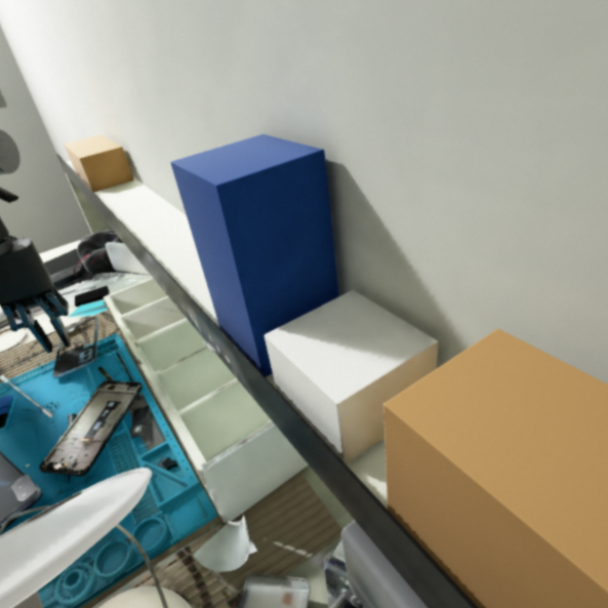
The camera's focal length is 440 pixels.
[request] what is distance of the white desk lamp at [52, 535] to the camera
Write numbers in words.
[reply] Two hundred fifty-four millimetres.
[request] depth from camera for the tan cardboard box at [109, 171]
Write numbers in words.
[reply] Eight hundred eighty-five millimetres.
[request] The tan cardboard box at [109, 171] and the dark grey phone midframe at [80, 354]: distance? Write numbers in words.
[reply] Three hundred eighty-two millimetres.
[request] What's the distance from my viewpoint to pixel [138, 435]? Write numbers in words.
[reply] Five hundred ninety millimetres.
